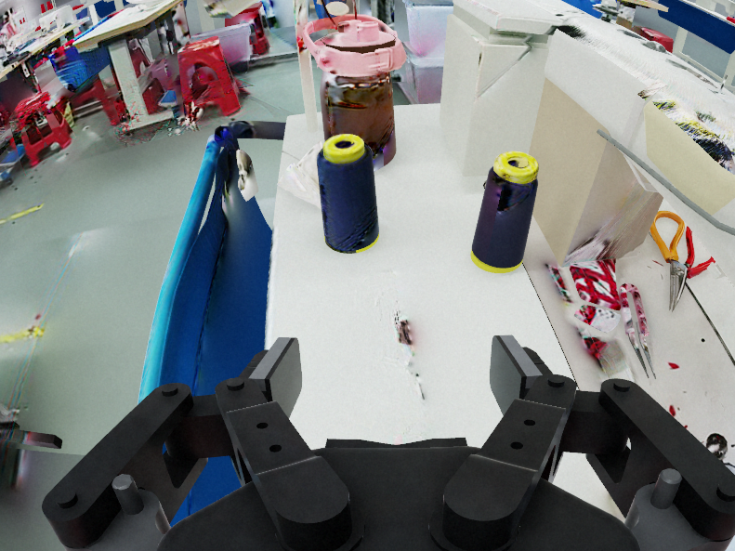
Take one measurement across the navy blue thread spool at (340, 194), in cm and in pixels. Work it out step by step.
True span ≈ 4.9 cm
Edge pixels: (319, 196), (375, 191)
Span in the image = sqrt((375 - 319)^2 + (196 - 191)^2) = 56 px
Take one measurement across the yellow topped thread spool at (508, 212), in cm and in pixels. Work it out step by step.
True span ≈ 4.4 cm
Edge pixels: (480, 206), (531, 217)
Span in the image = sqrt((531 - 480)^2 + (217 - 206)^2) = 52 px
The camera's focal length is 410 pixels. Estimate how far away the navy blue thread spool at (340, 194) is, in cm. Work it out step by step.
Depth = focal length * true span / span in the image = 410 * 4.9 / 56 = 35.9 cm
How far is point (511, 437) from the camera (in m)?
0.075
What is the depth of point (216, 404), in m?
0.103
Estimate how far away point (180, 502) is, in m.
0.084
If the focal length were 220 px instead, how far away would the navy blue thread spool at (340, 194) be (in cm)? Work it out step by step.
Depth = focal length * true span / span in the image = 220 * 4.9 / 56 = 19.2 cm
